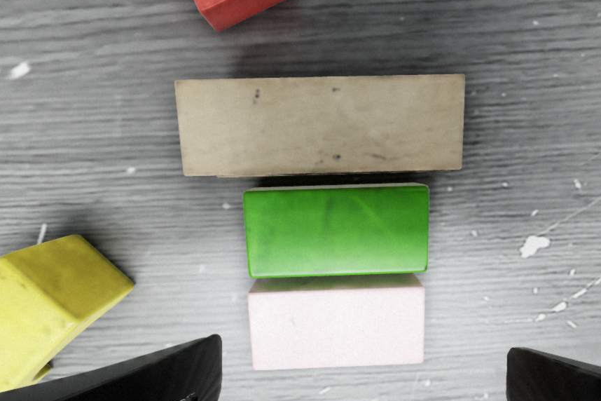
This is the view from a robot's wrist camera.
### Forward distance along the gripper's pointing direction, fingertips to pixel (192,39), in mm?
40 millimeters.

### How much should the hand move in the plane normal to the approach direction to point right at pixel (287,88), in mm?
19 millimeters to the left, 70 millimeters up.

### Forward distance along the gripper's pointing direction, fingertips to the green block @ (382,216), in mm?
28 millimeters.

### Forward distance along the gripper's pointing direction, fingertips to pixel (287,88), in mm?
12 millimeters.

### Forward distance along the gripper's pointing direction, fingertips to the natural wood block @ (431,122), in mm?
13 millimeters.

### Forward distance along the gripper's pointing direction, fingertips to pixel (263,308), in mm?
27 millimeters.

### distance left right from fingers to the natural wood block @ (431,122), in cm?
1.9 centimeters to the right.

